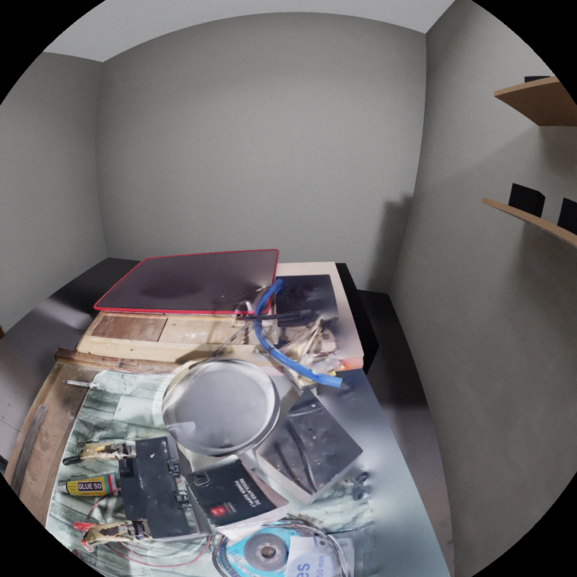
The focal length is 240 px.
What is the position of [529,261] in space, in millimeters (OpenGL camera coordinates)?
(870, 97, -527)

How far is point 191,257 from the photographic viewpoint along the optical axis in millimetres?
716

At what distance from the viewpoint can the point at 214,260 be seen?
70.7 cm

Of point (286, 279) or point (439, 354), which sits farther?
point (439, 354)

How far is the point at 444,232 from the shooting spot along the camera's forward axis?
3.936ft

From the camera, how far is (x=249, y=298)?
51.2cm

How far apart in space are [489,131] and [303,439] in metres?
1.401

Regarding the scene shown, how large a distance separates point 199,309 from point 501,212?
3.867 feet

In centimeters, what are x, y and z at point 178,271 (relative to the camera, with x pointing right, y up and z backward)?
(-30.9, 4.7, -61.4)

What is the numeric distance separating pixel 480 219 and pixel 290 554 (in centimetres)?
131.8

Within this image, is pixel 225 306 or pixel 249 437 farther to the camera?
pixel 225 306

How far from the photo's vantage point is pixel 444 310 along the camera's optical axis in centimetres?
114.0

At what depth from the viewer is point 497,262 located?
2.351ft

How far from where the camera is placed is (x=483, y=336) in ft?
2.510

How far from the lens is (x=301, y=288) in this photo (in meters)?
0.554

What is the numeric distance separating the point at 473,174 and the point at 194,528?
1521 millimetres

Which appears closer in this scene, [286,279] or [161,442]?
[161,442]
